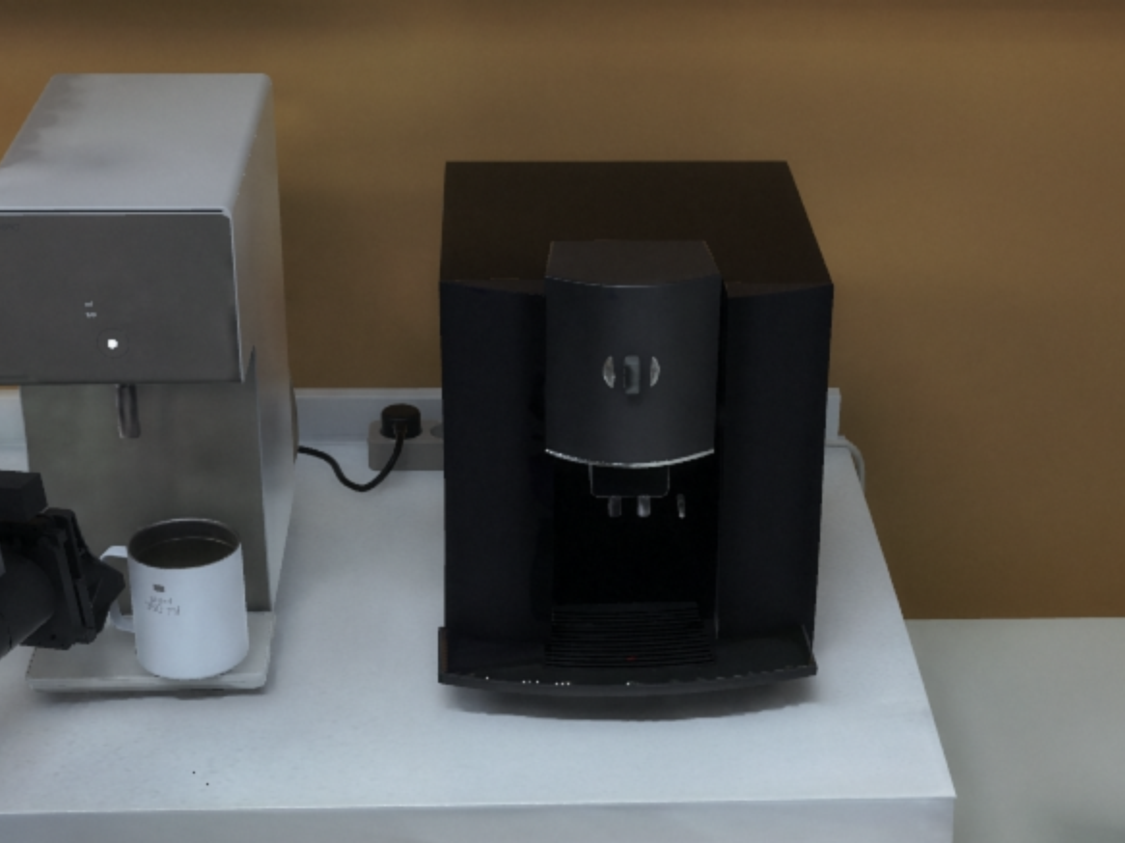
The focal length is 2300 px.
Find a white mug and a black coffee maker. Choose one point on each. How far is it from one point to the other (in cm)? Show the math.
White mug: at (180, 566), depth ≈ 175.2 cm
Black coffee maker: at (614, 425), depth ≈ 163.7 cm
Gap in the image plane ≈ 35.0 cm
Depth gap = 175.2 − 163.7 = 11.5 cm
Straight-line distance = √(gap in the image plane² + depth gap²) = √(35.0² + 11.5²) = 36.8 cm
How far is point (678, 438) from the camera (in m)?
1.655
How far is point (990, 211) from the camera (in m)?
2.105
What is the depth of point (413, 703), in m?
1.740
